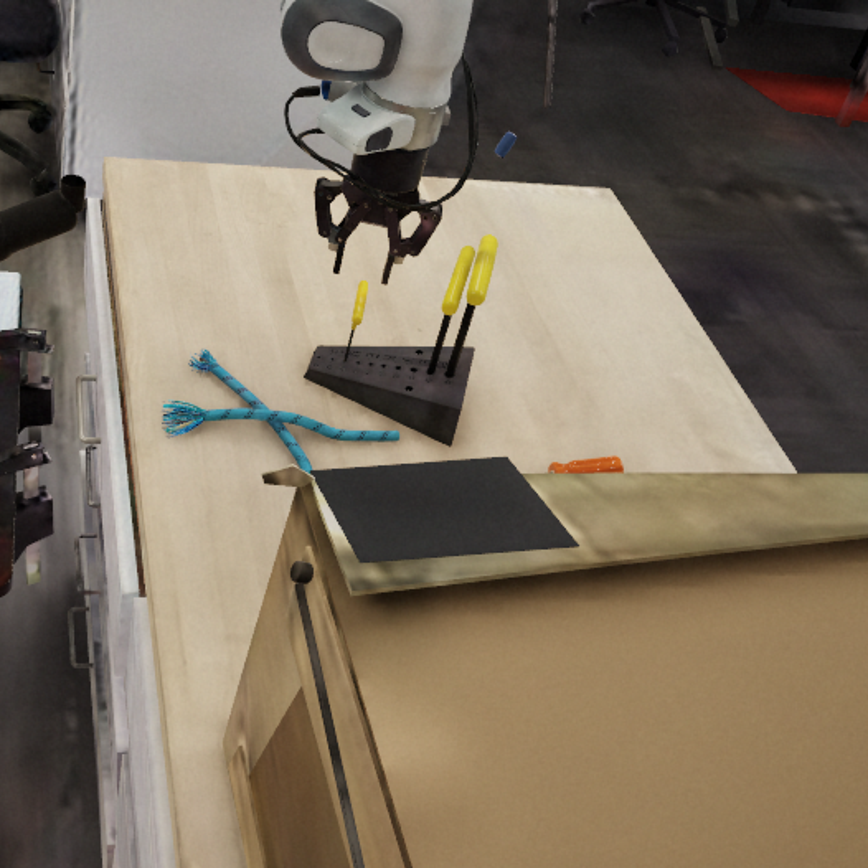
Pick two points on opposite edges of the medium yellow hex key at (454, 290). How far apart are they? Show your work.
True size ≈ 16.1 cm
Edges: (427, 373), (470, 245)
Apparent size = sqrt((470 - 427)^2 + (373 - 245)^2) = 135 px
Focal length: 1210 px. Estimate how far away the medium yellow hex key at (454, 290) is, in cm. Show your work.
Depth = focal length * true size / apparent size = 1210 * 16.1 / 135 = 144.3 cm
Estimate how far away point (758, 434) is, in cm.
156.2
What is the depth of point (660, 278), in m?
1.80
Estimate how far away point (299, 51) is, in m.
1.14
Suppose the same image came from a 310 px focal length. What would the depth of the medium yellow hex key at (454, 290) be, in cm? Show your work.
Depth = focal length * true size / apparent size = 310 * 16.1 / 135 = 37.0 cm
